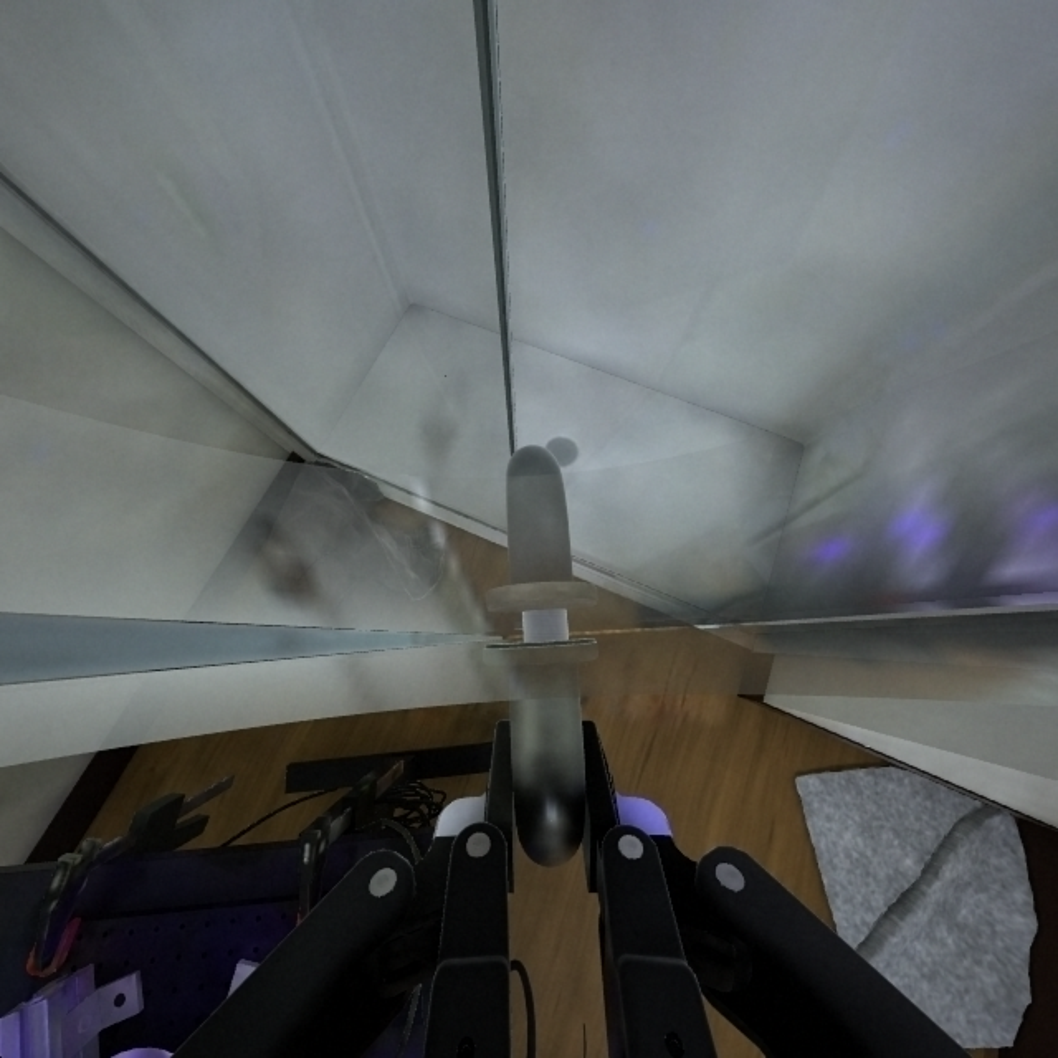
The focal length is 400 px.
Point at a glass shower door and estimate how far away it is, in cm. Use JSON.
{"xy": [908, 490], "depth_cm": 2.3}
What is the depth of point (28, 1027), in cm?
35.3
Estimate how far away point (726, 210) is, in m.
0.850
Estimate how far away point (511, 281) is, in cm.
125.2
